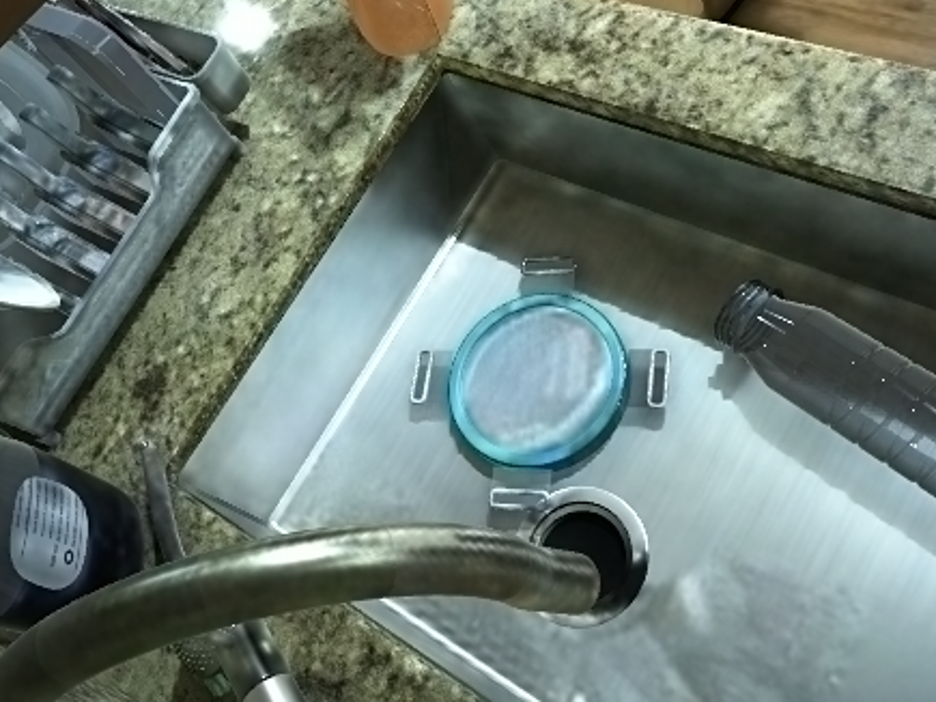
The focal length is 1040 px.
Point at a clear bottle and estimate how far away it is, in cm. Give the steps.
Pixel: (896, 397)
Edge pixels: (837, 432), (891, 348)
Size in the image = √((891 − 837)² + (432 − 348)²) = 100 px
Actual size ≈ 6.7 cm
Distance = focal length × actual size / size in the image = 1040 × 6.7 / 100 = 69.7 cm
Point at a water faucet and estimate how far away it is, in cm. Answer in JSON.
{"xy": [196, 604], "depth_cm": 29.4}
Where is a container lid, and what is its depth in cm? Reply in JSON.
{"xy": [541, 390], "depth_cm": 83.1}
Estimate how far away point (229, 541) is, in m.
0.714
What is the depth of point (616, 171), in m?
0.843
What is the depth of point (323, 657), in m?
0.650
